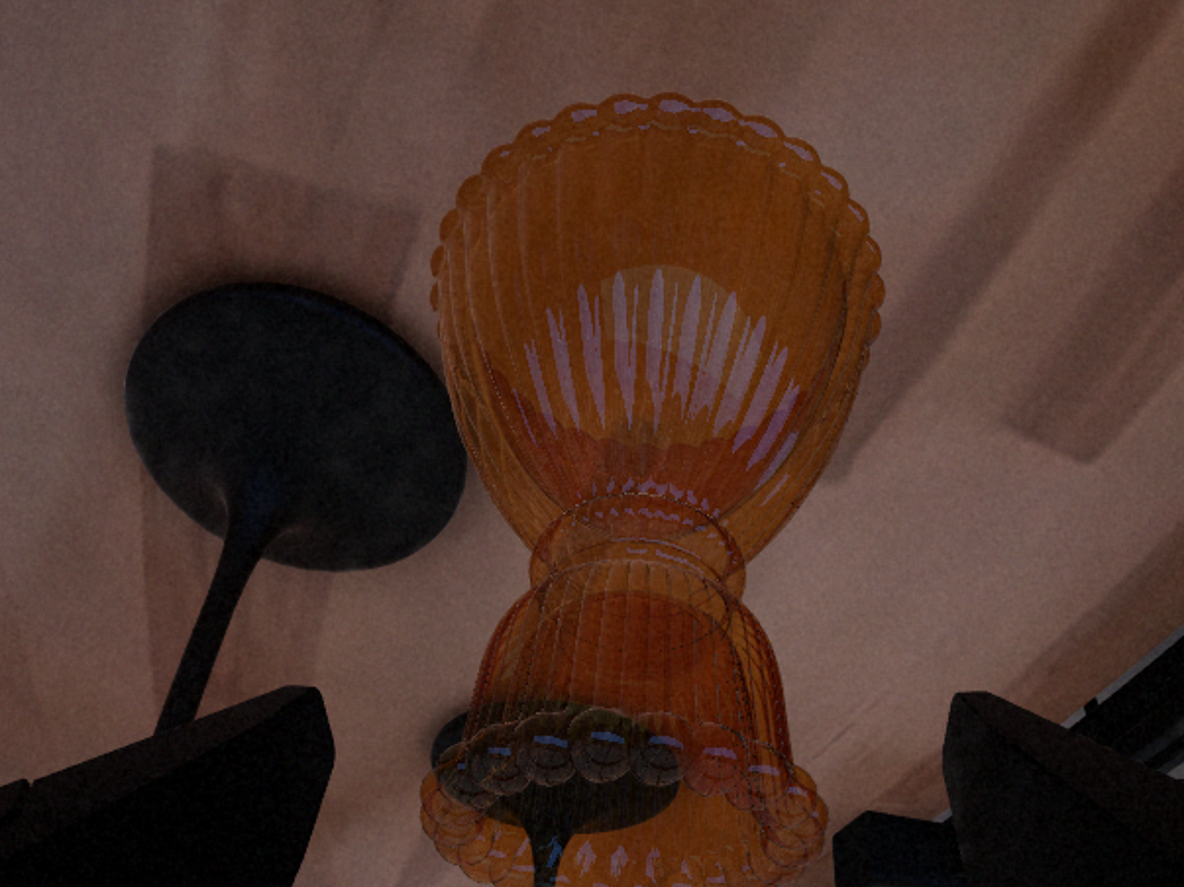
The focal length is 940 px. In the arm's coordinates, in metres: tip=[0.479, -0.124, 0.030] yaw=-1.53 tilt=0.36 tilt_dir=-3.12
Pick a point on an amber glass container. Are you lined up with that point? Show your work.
Amber glass container: pixel (593, 322)
Where the gripper would land: (634, 652)
Gap right in the image ≈ -0.004 m
Gap up in the image ≈ 0.023 m
Image right, in the arm's axes = (cos(yaw), sin(yaw)) = (cos(-1.53), sin(-1.53)) = (0.041, -0.999)
Image up, in the arm's axes = (-sin(yaw), cos(yaw)) = (0.999, 0.041)
Move = gap right × image right + gap up × image up = -0.004 × (0.041, -0.999) + 0.023 × (0.999, 0.041) = (0.023, 0.005) m
Target = tip + move = (0.479, -0.124) + (0.023, 0.005) = (0.502, -0.119) m
Length of the move = √(0.023² + 0.005²) = 0.024 m
Lined up (within 0.02 m)? 0.024 ≥ 0.02, so no
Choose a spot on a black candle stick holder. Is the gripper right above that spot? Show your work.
Black candle stick holder: pixel (246, 375)
Where the gripper would land: (634, 652)
Gap right in the image ≈ -0.068 m
Gap up in the image ≈ -0.004 m
Image right, in the arm's axes = (cos(yaw), sin(yaw)) = (cos(-1.53), sin(-1.53)) = (0.041, -0.999)
Image up, in the arm's axes = (-sin(yaw), cos(yaw)) = (0.999, 0.041)
Move = gap right × image right + gap up × image up = -0.068 × (0.041, -0.999) + (-0.004) × (0.999, 0.041) = (-0.007, 0.068) m
Target = tip + move = (0.479, -0.124) + (-0.007, 0.068) = (0.472, -0.056) m
Length of the move = √((-0.007)² + 0.068²) = 0.068 m
Lined up (within 0.02 m)? 0.068 ≥ 0.02, so no
